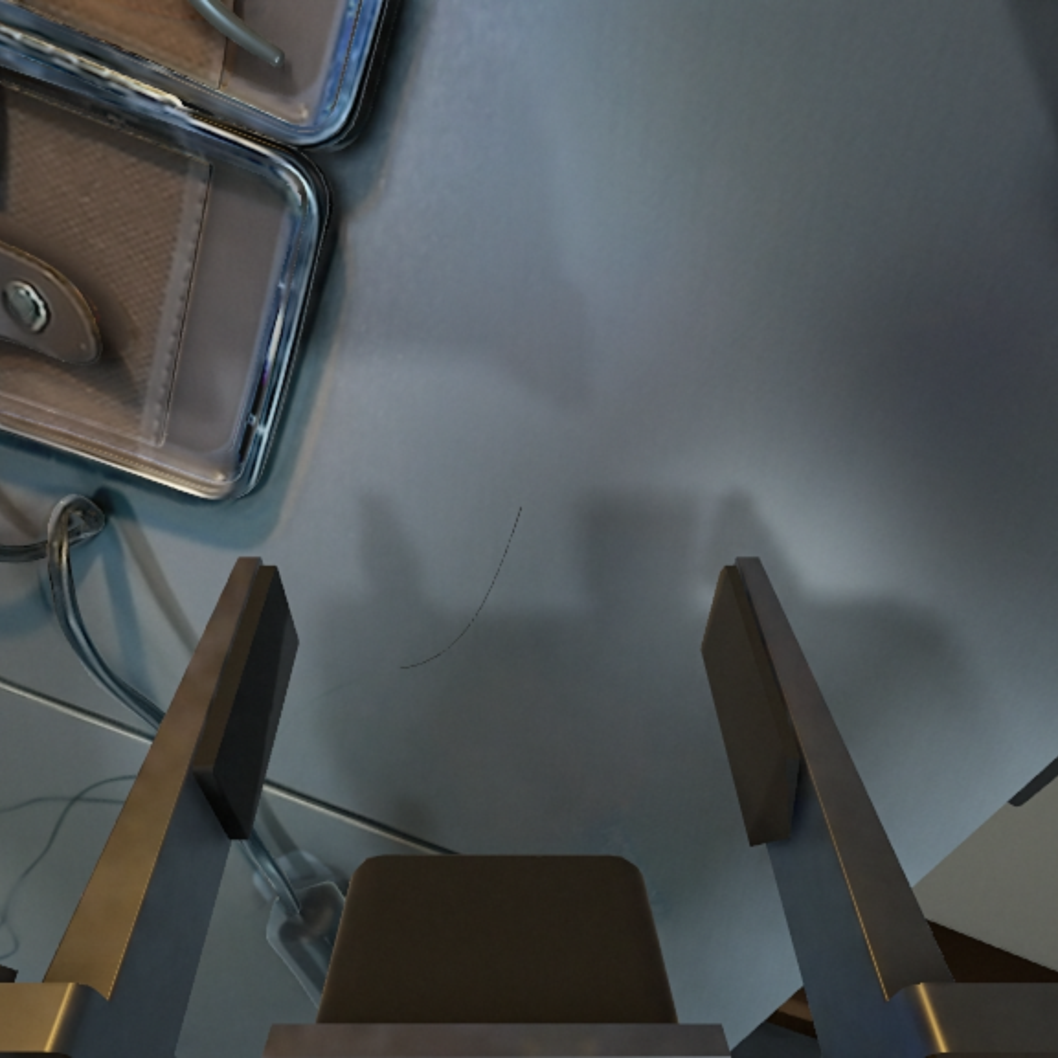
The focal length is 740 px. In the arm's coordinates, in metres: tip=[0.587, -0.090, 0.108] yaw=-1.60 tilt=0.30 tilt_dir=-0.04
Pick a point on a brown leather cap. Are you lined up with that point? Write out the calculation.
Brown leather cap: at (61, 327)
Where the gripper would land: (497, 488)
Gap right in the image ~ -0.094 m
Gap up in the image ~ 0.044 m
Image right, in the arm's axes = (cos(yaw), sin(yaw)) = (cos(-1.60), sin(-1.60)) = (-0.029, -1.000)
Image up, in the arm's axes = (-sin(yaw), cos(yaw)) = (1.000, -0.029)
Move = gap right * image right + gap up * image up = -0.094 * (-0.029, -1.000) + 0.044 * (1.000, -0.029) = (0.047, 0.093) m
New position = tip + move = (0.587, -0.090) + (0.047, 0.093) = (0.634, 0.003) m
Distance to move = sqrt(0.047**2 + 0.093**2) = 0.104 m
Lined up (within 0.02 m)? 0.104 >= 0.02, so no
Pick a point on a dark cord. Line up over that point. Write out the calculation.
Dark cord: at (85, 651)
Where the gripper would land: (497, 488)
Gap right in the image ~ -0.099 m
Gap up in the image ~ -0.030 m
Image right, in the arm's axes = (cos(yaw), sin(yaw)) = (cos(-1.60), sin(-1.60)) = (-0.029, -1.000)
Image up, in the arm's axes = (-sin(yaw), cos(yaw)) = (1.000, -0.029)
Move = gap right * image right + gap up * image up = -0.099 * (-0.029, -1.000) + (-0.030) * (1.000, -0.029) = (-0.027, 0.100) m
New position = tip + move = (0.587, -0.090) + (-0.027, 0.100) = (0.560, 0.010) m
Distance to move = sqrt((-0.027)**2 + 0.100**2) = 0.104 m
Lined up before the move (within 0.02 m)? 0.104 >= 0.02, so no
